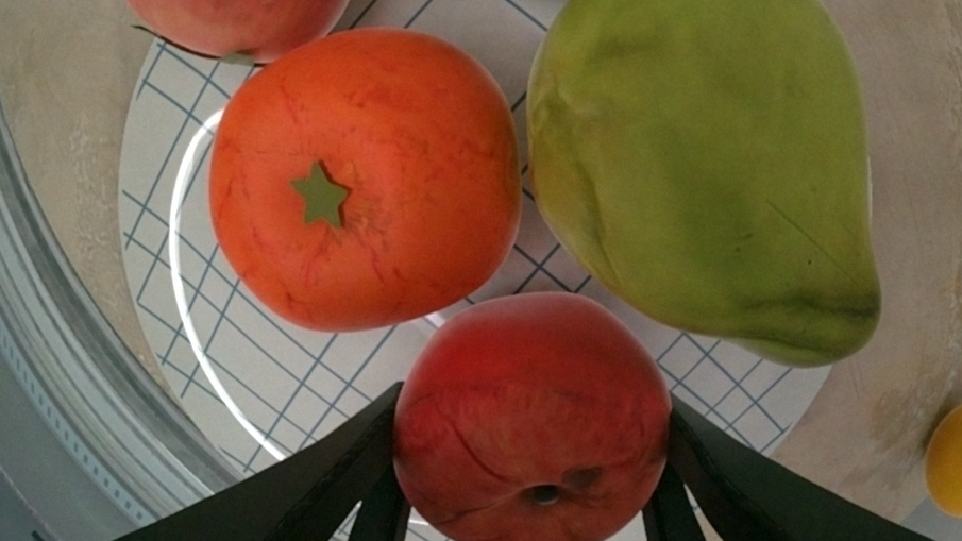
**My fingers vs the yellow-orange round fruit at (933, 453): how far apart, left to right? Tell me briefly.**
Roughly 10.0 inches right for the yellow-orange round fruit at (933, 453).

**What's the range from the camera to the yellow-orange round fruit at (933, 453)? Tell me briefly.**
Looks like 5.3 inches.

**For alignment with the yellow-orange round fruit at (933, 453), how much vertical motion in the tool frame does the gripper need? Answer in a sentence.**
Go 3.8 inches down.

